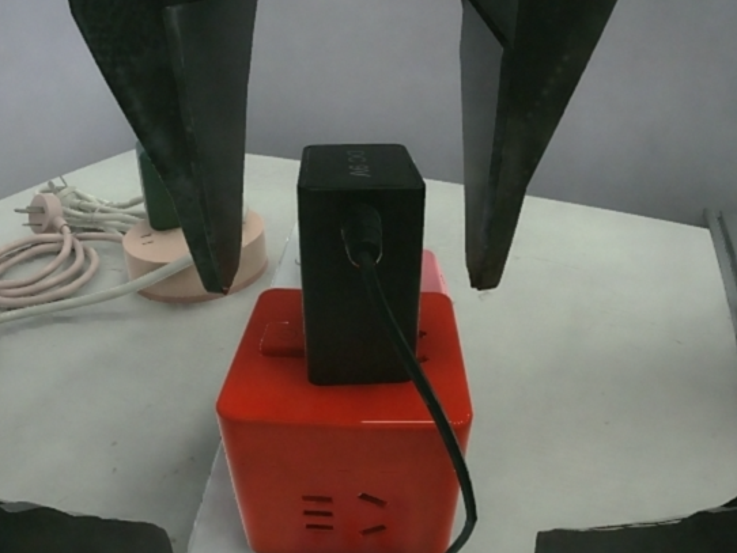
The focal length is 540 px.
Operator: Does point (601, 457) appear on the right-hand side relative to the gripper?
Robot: yes
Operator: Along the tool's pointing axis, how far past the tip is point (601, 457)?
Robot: around 92mm
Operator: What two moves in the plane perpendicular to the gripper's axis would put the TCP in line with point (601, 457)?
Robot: right 107mm, then down 49mm
